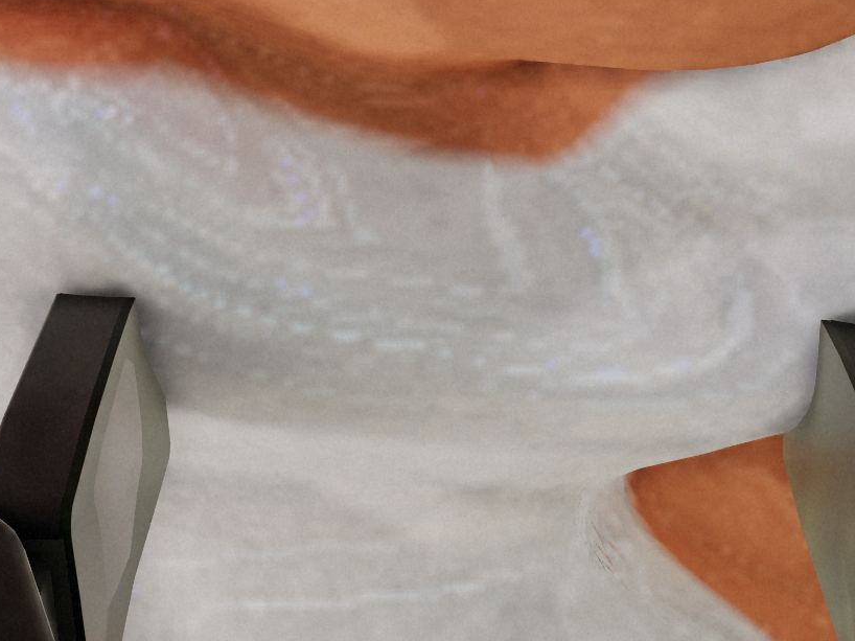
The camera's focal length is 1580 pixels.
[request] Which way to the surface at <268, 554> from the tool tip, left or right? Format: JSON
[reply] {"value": "left"}
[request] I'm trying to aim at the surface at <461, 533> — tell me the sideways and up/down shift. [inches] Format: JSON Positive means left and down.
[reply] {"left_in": 0.0, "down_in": 1.1}
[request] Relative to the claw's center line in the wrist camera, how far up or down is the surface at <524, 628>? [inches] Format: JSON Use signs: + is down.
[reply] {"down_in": 1.7}
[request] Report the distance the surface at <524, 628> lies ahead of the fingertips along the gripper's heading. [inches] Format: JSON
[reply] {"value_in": 0.3}
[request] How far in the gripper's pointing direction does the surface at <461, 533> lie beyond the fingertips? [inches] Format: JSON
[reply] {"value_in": 0.2}
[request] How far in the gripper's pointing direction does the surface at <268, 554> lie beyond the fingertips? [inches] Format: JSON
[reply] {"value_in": 0.4}
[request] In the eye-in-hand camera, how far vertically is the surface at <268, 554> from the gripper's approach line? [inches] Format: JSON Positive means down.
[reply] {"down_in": 1.3}
